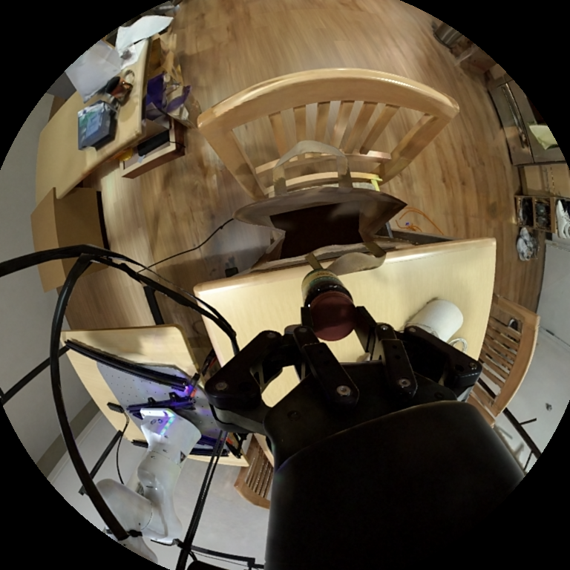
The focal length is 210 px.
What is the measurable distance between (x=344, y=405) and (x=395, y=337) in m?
0.06

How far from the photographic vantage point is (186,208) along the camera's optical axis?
1.10 meters

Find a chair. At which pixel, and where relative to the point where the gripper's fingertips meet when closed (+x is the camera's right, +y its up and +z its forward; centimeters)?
(306,91), offset (-0.5, 32.5, 5.9)

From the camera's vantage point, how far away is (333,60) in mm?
762

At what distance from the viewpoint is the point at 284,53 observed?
75.9 cm

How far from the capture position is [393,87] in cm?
20.0

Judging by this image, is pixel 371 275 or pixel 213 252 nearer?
pixel 371 275

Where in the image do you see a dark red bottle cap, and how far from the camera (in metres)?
(330,320), 0.161 metres

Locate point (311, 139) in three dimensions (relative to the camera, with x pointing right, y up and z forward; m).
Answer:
(0.143, 0.794, 0.958)

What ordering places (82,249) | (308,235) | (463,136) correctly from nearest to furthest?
1. (82,249)
2. (308,235)
3. (463,136)

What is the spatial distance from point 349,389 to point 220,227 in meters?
1.18

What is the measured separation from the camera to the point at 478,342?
0.43 meters

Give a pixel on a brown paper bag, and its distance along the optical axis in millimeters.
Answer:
(346, 223), 652 millimeters

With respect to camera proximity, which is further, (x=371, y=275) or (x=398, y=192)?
(x=398, y=192)

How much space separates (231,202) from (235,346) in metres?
1.12

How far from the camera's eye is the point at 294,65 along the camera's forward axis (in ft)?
2.61

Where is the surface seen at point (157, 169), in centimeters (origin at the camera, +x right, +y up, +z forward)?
(-80.4, 72.9, 103.0)

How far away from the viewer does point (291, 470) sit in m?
0.04

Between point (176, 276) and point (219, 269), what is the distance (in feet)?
1.02

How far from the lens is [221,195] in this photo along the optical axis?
1075 millimetres
